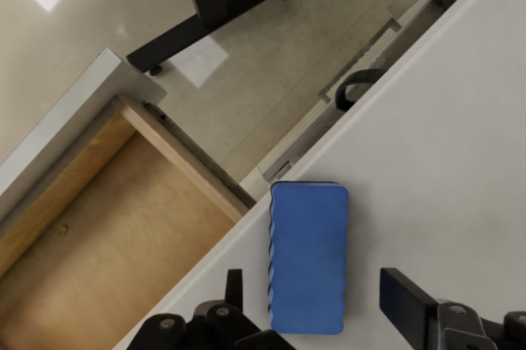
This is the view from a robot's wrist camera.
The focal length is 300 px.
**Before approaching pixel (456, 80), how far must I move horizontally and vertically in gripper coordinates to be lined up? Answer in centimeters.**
Right 12.0 centimeters / up 11.7 centimeters

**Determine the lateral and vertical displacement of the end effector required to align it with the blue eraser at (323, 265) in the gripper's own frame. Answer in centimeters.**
Right 2.2 centimeters / down 1.3 centimeters

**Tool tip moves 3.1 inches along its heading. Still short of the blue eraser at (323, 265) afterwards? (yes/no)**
No

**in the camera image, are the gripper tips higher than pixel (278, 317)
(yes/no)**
Yes

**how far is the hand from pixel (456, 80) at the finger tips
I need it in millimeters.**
Around 182 millimeters

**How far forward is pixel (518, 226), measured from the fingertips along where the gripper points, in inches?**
Around 2.8 inches

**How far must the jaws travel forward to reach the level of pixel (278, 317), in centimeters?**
Around 5.1 centimeters

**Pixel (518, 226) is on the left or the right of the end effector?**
Right

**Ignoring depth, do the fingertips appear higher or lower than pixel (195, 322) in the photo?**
Higher

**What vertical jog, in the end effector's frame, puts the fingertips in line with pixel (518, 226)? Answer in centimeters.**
Up 1.0 centimeters

